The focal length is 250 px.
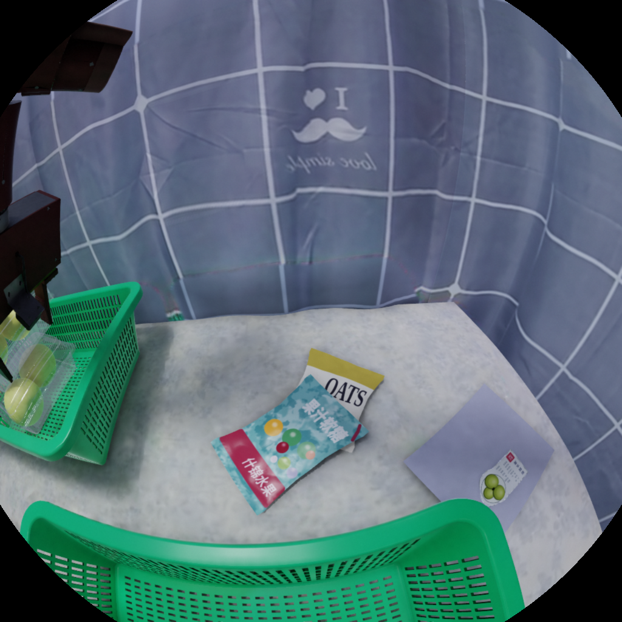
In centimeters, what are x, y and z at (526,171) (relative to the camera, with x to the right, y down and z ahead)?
(31.2, -20.2, 23.0)

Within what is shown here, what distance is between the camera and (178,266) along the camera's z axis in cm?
32.1

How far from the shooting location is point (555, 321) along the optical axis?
24.3 centimetres

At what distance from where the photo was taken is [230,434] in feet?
0.758

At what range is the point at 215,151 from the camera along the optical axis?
23.9 centimetres

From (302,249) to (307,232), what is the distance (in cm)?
2.4

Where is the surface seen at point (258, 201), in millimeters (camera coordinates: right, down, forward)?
(-62, -130, 276)

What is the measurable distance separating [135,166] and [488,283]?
22.64 inches

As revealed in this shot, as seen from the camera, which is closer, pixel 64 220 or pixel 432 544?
pixel 432 544

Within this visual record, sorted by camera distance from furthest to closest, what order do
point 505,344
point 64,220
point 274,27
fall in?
point 505,344 → point 64,220 → point 274,27

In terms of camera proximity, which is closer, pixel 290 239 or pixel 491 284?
pixel 290 239

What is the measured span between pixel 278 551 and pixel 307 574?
0.046 m

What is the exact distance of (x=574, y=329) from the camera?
0.693ft

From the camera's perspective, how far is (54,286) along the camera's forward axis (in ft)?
0.940

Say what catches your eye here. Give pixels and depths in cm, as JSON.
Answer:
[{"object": "white sticker", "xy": [488, 485], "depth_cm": 16.7}, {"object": "lavender sheet", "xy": [454, 477], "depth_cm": 18.3}, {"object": "green plastic bin", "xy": [104, 355], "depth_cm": 19.1}, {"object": "colorful snack packet", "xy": [257, 453], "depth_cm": 21.4}]

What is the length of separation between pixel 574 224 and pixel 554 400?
0.889 ft

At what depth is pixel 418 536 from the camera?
87mm

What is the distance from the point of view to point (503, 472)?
17.3cm
